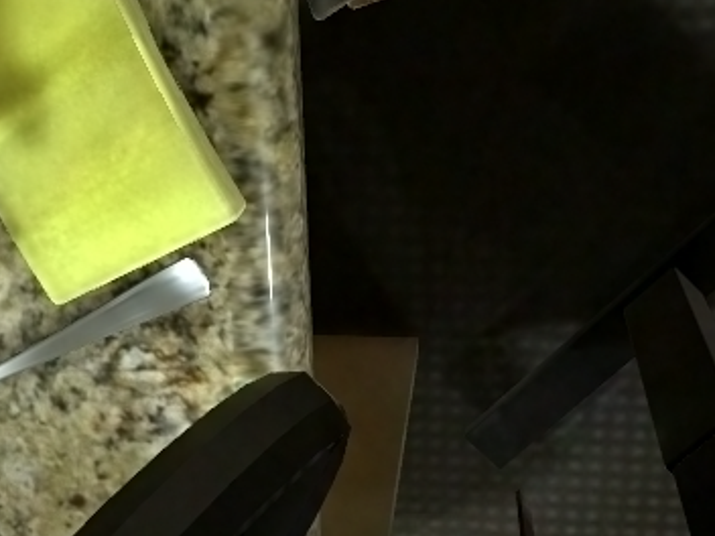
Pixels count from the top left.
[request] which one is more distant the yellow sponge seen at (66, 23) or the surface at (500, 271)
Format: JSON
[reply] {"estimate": "surface at (500, 271)"}
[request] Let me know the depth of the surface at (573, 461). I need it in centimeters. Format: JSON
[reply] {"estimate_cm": 144.5}
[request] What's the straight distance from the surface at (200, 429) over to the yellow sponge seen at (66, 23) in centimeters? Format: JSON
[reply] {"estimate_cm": 29.0}
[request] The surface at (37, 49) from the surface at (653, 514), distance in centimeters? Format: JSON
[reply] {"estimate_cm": 128.9}
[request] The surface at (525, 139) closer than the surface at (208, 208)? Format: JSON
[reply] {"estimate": false}
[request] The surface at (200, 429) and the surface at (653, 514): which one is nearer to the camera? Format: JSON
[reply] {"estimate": "surface at (200, 429)"}
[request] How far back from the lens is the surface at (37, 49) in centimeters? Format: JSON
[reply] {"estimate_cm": 33.7}
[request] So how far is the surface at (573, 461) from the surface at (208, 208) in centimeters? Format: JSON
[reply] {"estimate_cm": 117.8}
